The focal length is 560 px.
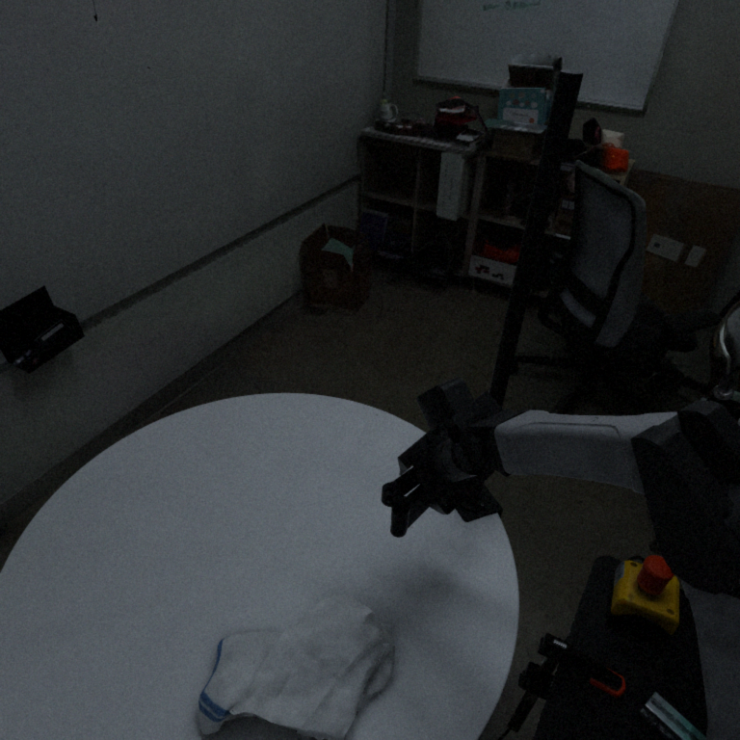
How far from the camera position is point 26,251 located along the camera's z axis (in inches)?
64.25

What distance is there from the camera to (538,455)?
56.9 cm

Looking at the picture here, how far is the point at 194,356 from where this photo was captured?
2440mm

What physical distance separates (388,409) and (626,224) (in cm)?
114.4

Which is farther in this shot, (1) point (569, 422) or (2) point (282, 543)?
(2) point (282, 543)

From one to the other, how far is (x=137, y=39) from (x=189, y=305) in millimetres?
953

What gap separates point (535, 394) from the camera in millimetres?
2521

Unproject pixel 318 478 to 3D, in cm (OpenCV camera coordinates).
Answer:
(-10.6, 22.3, 116.1)

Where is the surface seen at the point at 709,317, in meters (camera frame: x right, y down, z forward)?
(1.218, -0.188, 2.024)

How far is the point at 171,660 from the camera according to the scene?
2.820ft

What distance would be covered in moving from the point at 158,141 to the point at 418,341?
4.829 ft

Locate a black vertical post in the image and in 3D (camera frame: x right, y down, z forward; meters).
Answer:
(557, 123), at (0.226, -0.297, 0.680)

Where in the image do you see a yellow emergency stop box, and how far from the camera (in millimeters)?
(658, 617), 734 millimeters

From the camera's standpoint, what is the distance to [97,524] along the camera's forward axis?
3.446 feet

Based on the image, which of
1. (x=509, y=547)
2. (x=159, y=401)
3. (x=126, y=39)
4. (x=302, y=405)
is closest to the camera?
(x=509, y=547)

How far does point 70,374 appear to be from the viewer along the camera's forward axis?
191.6 cm

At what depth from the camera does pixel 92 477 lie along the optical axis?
3.740 feet

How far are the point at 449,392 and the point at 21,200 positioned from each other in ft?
4.83

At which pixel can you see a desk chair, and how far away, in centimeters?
(615, 307), 204.3 centimeters

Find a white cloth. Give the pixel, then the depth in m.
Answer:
[316, 653], 0.815 m
